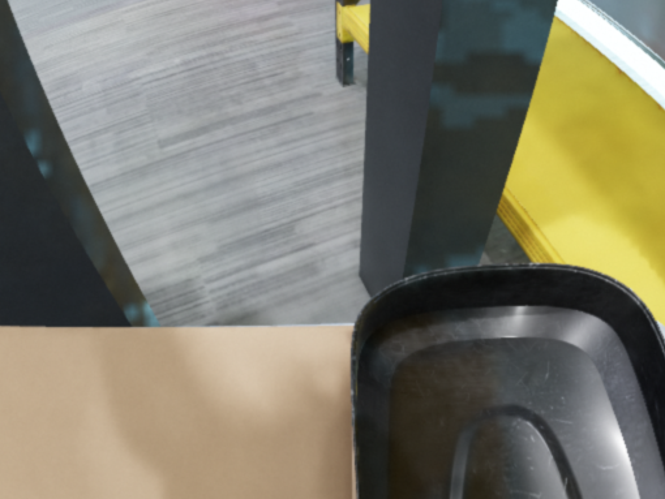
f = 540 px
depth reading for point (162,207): 110.4 centimetres
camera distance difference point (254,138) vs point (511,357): 98.0 centimetres
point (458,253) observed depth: 77.7 centimetres
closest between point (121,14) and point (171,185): point (171,185)
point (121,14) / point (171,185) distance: 92.6 centimetres
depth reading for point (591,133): 90.1 centimetres
